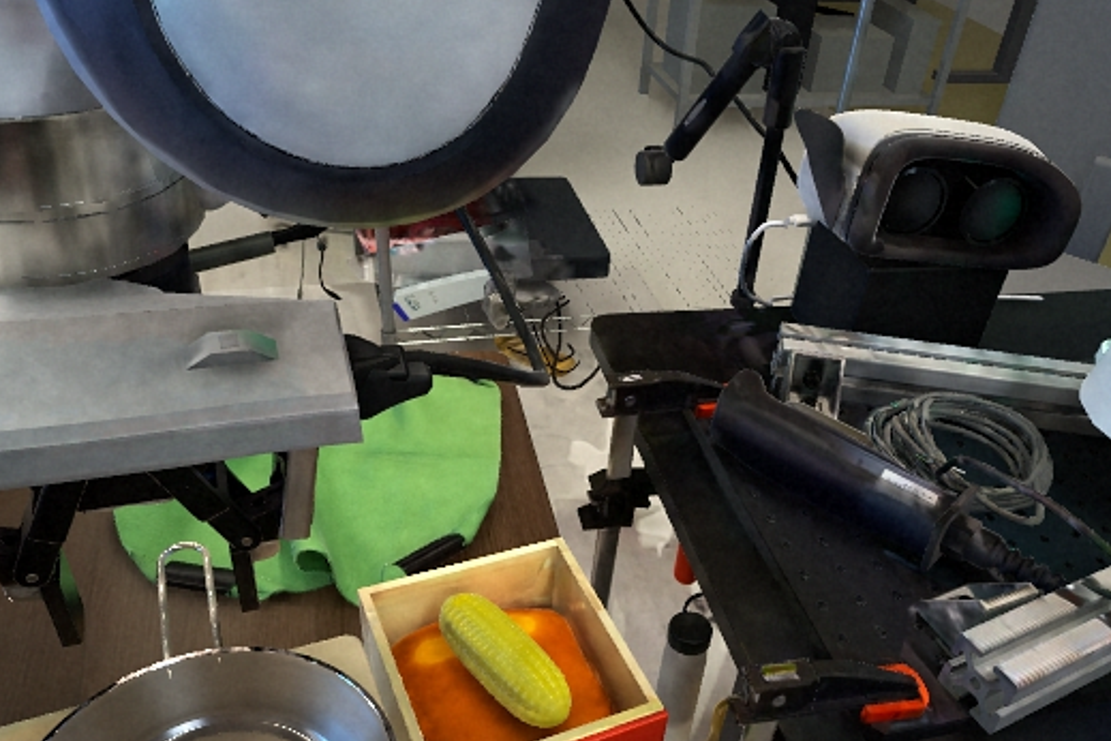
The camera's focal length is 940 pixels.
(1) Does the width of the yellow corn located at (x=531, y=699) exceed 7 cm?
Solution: No.
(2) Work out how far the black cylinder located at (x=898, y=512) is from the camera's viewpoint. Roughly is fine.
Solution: 57 cm.
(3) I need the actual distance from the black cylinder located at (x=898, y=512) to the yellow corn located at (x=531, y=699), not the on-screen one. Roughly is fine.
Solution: 26 cm.
